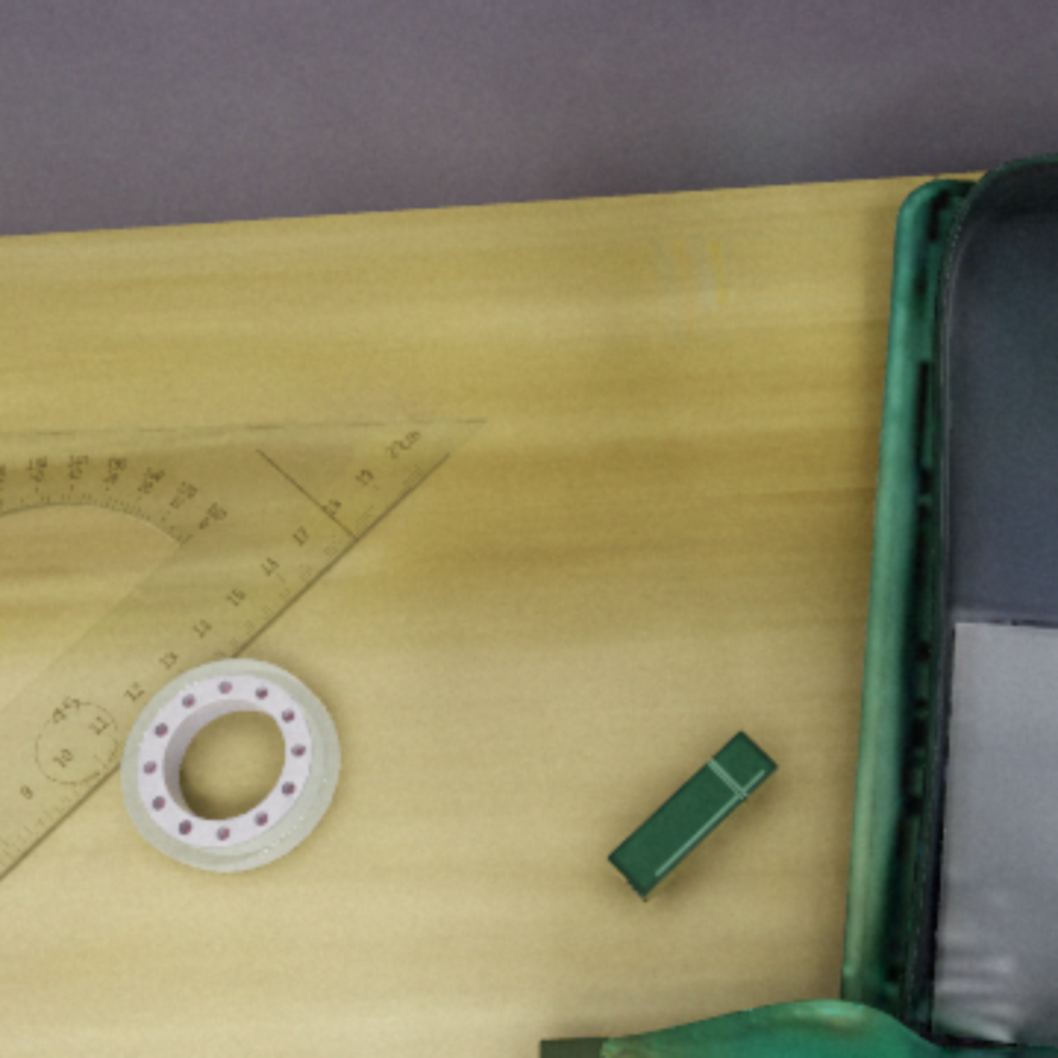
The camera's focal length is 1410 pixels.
How far is it from the clear set square at [248, 501] over to the small green box at [721, 777], in centimeters?
Answer: I get 13.1 centimeters.
How wide is the white tape roll, so I know how far to open the claw, in centimeters?
Answer: About 4.4 centimeters.
